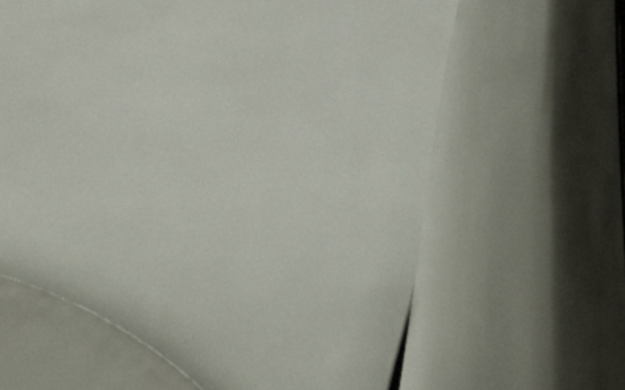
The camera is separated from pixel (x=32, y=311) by 38.6 cm.
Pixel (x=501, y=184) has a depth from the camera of 22.1 cm.
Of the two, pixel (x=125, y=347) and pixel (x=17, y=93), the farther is pixel (x=17, y=93).
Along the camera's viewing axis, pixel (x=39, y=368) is 38.3 cm out.
